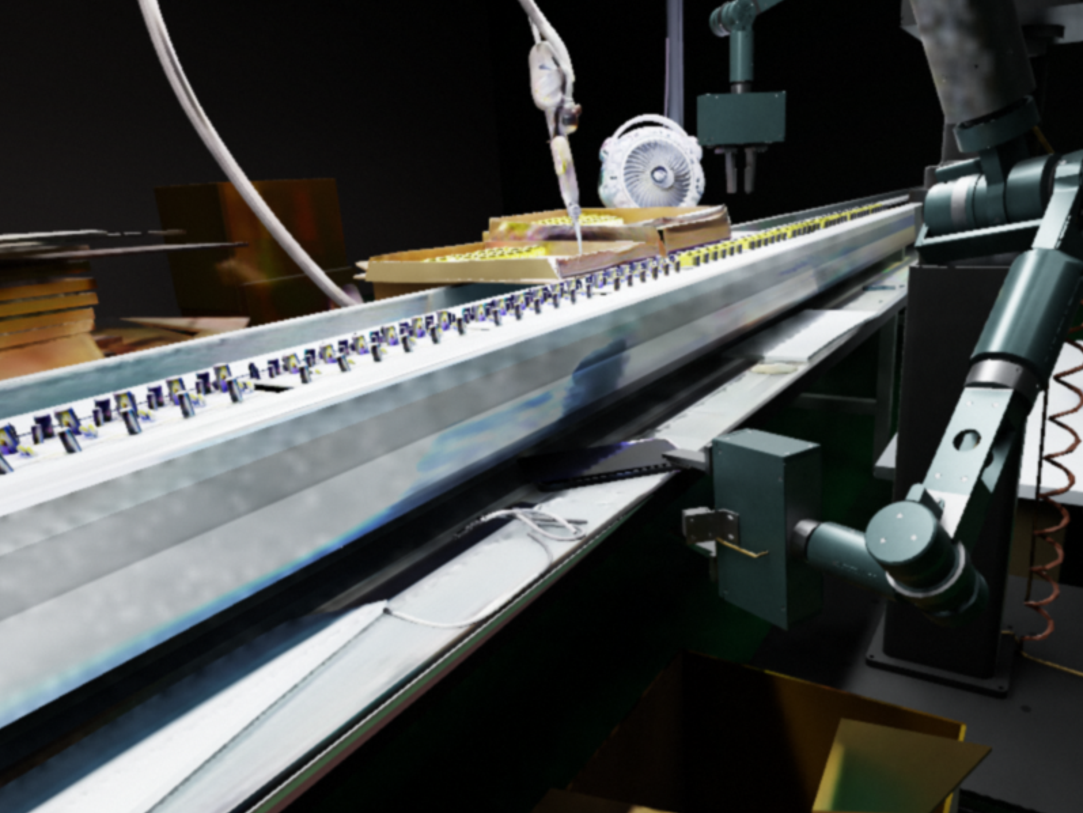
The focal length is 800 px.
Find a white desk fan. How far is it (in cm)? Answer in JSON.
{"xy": [665, 161], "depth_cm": 198.1}
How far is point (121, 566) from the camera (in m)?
0.41
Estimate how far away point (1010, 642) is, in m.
1.11
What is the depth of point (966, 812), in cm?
88.0
